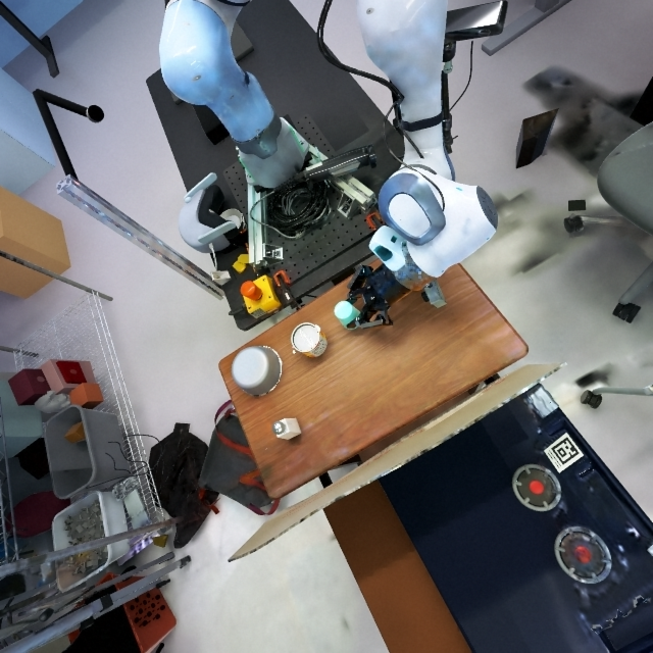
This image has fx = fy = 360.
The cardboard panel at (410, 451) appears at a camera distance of 22.8 inches.
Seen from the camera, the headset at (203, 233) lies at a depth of 36.6 inches.
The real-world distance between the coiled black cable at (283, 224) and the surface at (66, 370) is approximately 55.7 inches.
